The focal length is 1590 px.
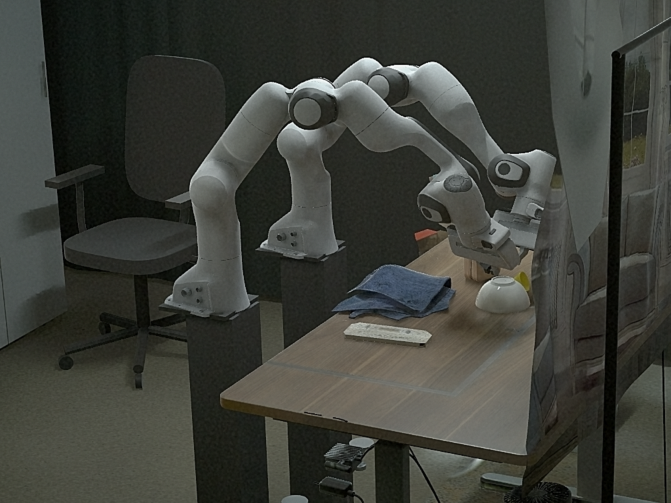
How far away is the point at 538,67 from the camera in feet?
18.945

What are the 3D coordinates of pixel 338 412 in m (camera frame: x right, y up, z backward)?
(0.006, -0.352, -3.473)

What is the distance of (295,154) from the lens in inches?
170.92

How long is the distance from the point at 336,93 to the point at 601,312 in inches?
34.36

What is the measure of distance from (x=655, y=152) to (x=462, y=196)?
0.469 m

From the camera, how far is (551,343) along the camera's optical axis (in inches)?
130.35

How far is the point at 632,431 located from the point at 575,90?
256.4 centimetres

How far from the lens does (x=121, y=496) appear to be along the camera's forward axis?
502.9cm

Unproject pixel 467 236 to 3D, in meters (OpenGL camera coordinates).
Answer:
(0.323, 0.038, -3.904)

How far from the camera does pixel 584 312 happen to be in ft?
11.355

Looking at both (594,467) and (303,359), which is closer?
(303,359)

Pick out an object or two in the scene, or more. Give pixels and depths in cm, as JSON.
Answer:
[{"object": "blue towel", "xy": [411, 293], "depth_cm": 407.2}, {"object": "white bowl", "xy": [493, 295], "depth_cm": 402.9}]

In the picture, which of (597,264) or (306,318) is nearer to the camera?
(597,264)

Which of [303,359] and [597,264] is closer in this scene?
[597,264]

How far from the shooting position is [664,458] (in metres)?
4.740

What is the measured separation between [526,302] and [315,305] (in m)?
0.720

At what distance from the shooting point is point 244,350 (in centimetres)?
411.9

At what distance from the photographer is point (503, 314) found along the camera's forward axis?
4.019 meters
